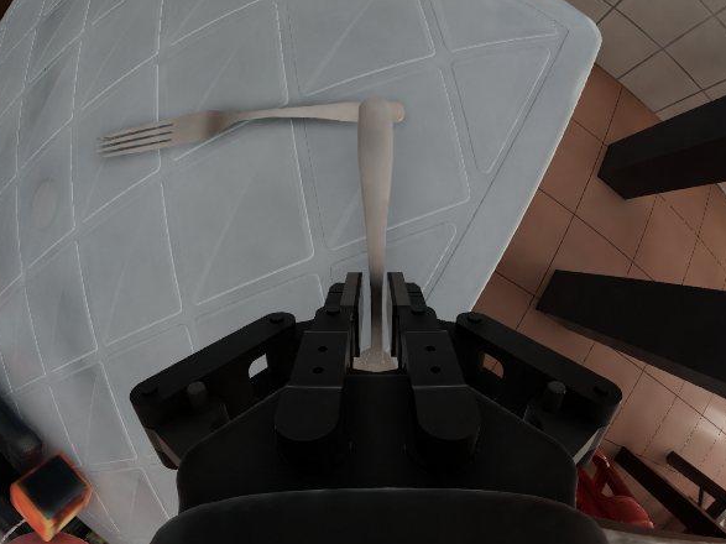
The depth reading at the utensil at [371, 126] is 15.9 cm.
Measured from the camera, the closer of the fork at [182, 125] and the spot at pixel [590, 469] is the fork at [182, 125].
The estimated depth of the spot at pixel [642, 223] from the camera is 95.0 cm.
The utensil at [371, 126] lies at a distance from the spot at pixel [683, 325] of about 60.8 cm.
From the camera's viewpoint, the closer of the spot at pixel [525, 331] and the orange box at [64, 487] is the orange box at [64, 487].
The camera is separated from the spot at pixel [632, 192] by 87.3 cm.
